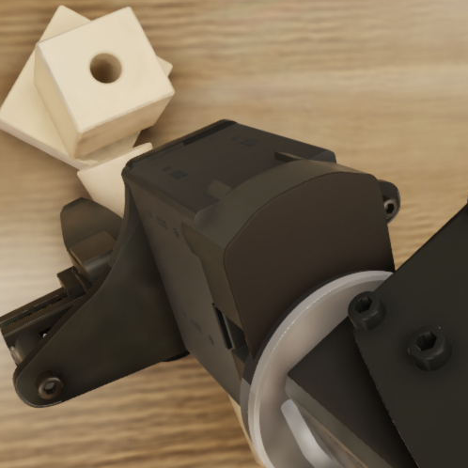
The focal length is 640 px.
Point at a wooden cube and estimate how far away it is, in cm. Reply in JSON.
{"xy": [89, 84], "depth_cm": 18.1}
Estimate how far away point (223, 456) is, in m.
0.21
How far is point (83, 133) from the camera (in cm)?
18.0
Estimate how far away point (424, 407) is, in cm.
7.5
